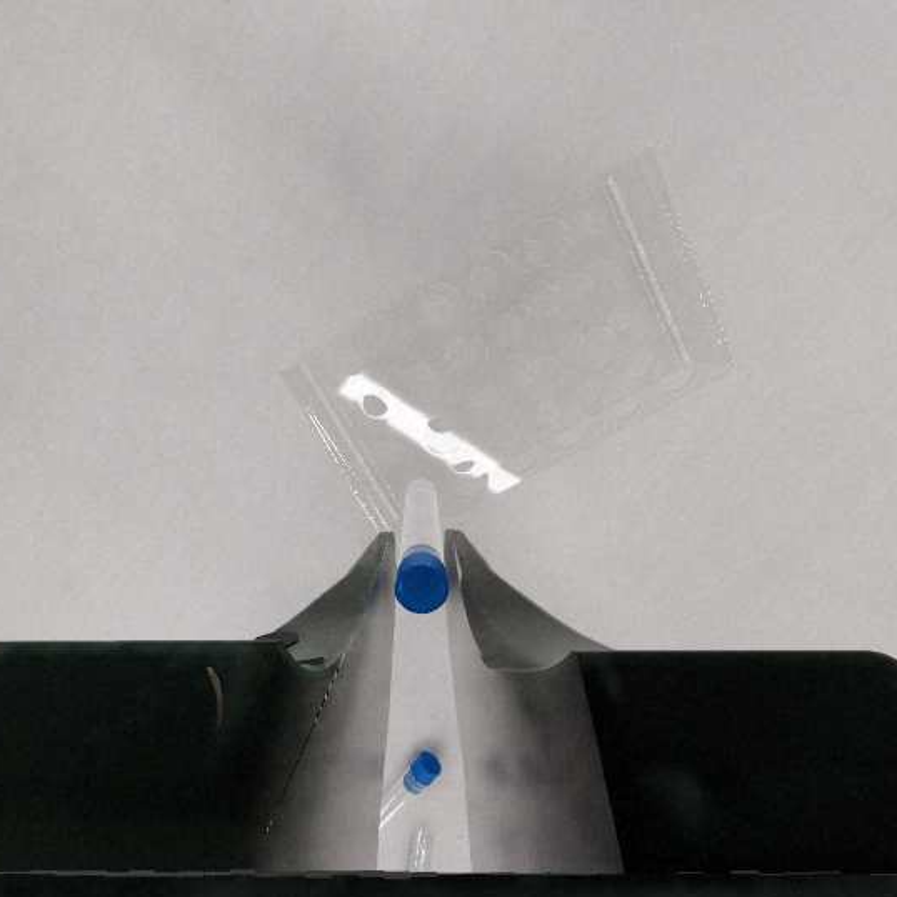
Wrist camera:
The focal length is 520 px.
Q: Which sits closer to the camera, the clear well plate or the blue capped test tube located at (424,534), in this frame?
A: the blue capped test tube
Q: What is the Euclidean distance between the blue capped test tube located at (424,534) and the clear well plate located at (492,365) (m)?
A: around 0.06 m
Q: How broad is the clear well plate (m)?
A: around 0.07 m
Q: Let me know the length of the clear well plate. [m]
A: around 0.13 m
